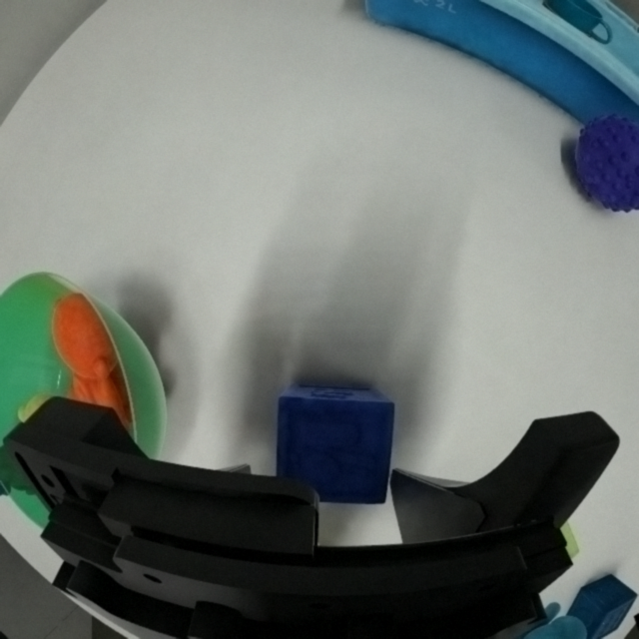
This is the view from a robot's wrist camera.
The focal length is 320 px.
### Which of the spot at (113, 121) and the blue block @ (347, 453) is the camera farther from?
The spot at (113, 121), I'd say.

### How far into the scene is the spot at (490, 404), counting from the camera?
It's about 191 mm away.

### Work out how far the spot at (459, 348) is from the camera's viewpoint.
The spot at (459, 348) sits about 196 mm away.

